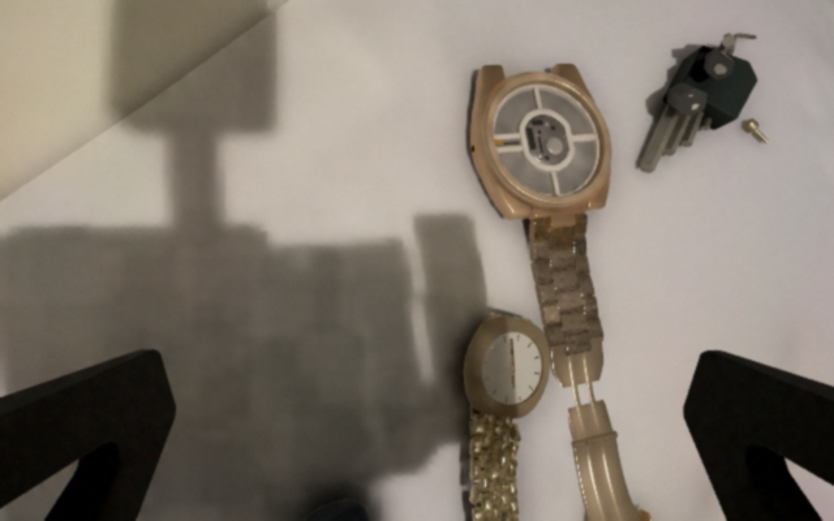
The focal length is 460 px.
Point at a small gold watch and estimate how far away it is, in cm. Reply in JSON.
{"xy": [516, 378], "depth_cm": 15.3}
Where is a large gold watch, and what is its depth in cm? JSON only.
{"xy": [542, 126], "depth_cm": 17.1}
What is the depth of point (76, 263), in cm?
13.6
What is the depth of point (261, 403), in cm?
14.2
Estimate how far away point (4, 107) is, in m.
0.142
